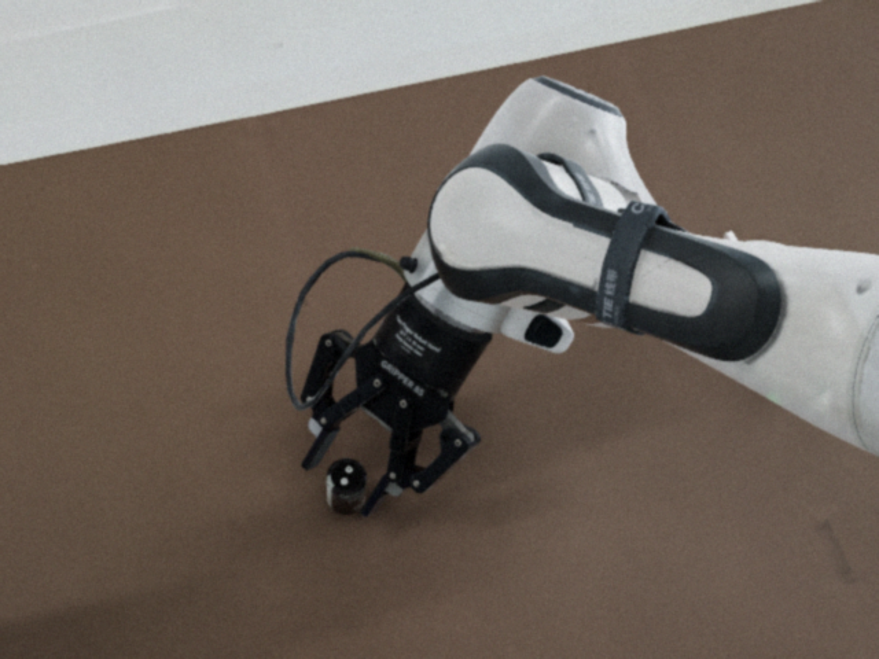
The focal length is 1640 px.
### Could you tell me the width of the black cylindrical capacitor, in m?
0.03

